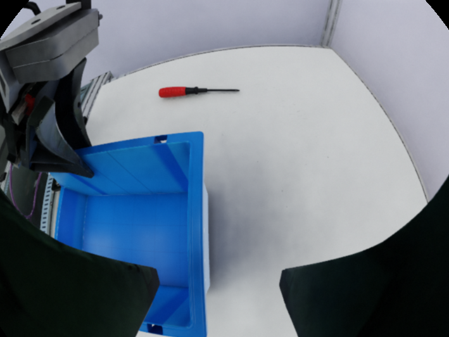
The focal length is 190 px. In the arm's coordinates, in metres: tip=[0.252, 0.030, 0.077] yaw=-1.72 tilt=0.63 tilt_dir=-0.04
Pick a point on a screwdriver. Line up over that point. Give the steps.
Screwdriver: pixel (167, 91)
Spot straight below the gripper: (232, 259)
Gap right in the image ≈ -0.124 m
Gap up in the image ≈ 0.296 m
Image right, in the arm's axes = (cos(yaw), sin(yaw)) = (cos(-1.72), sin(-1.72)) = (-0.149, -0.989)
Image up, in the arm's axes = (-sin(yaw), cos(yaw)) = (0.989, -0.149)
Move = gap right × image right + gap up × image up = -0.124 × (-0.149, -0.989) + 0.296 × (0.989, -0.149) = (0.311, 0.079) m
Target = tip + move = (0.252, 0.030) + (0.311, 0.079) = (0.563, 0.109) m
Distance to move = √(0.311² + 0.079²) = 0.321 m
Already lined up (within 0.02 m)? 0.321 ≥ 0.02, so no
